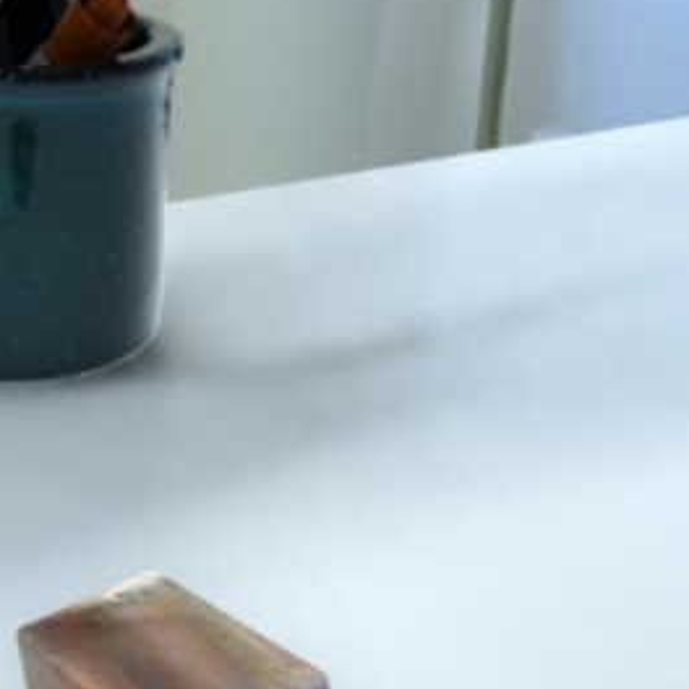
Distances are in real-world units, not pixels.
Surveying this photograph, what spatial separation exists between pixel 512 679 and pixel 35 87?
19.7 cm

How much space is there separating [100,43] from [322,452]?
0.12 m

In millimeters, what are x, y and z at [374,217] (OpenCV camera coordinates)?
(11, -47, 665)

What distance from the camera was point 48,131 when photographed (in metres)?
0.47

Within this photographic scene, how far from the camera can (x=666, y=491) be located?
1.541 ft

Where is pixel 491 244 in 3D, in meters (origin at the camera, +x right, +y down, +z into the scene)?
(0.052, -0.036, 0.646)

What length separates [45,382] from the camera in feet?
1.65

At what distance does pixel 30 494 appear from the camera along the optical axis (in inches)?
17.33

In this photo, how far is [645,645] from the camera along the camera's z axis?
1.308ft

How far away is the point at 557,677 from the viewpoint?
0.38 metres

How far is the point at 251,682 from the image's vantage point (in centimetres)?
34.1

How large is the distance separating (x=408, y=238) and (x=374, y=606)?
0.26 meters

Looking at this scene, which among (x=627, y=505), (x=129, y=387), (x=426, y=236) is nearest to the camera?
(x=627, y=505)

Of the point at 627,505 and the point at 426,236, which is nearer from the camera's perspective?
the point at 627,505

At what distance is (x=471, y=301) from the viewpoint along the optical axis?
589 mm

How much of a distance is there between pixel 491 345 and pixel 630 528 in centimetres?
11.7
